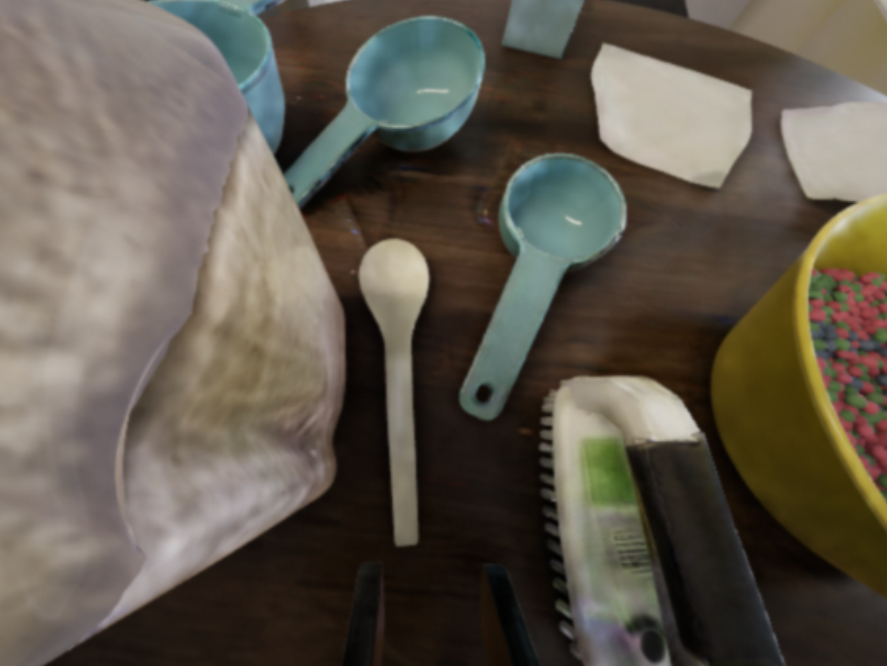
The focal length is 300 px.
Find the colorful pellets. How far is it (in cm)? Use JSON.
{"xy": [850, 303], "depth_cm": 13.5}
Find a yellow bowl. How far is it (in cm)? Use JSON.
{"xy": [807, 483], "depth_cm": 10.0}
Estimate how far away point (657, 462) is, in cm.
8.4
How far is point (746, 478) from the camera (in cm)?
13.2
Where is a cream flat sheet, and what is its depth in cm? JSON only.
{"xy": [642, 93], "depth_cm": 23.5}
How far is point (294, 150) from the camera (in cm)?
20.6
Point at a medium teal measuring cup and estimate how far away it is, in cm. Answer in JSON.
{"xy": [401, 82], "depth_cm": 21.1}
